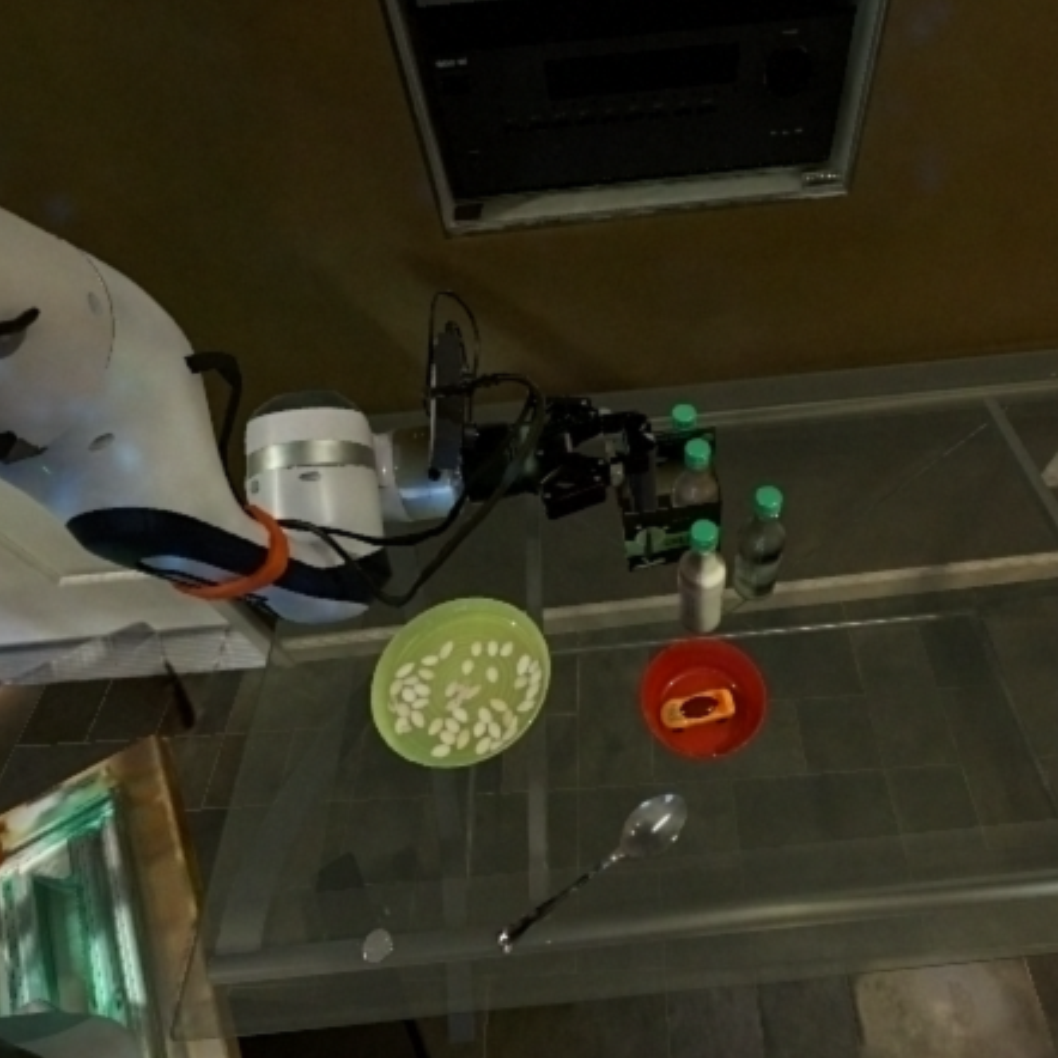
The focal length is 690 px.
Let's figure out how wide the green plate is. In centimetres, please.
about 18.5 centimetres
What's the grasp width for the red bowl in centimetres?
about 12.0 centimetres
Estimate depth: the red bowl. In centimetres, please.
about 72.3 centimetres
